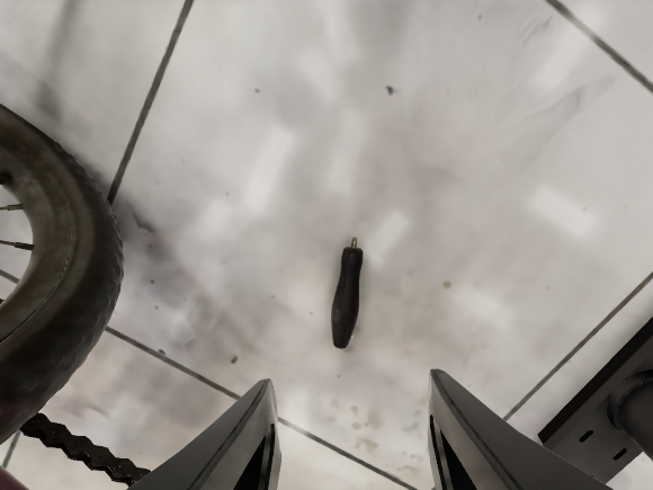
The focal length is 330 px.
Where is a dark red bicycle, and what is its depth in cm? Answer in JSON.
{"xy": [61, 323], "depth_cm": 15.6}
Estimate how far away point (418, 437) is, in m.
0.336
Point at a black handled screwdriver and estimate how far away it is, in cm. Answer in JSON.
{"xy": [339, 326], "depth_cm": 27.3}
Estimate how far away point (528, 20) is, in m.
0.222
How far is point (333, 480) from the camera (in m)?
0.358
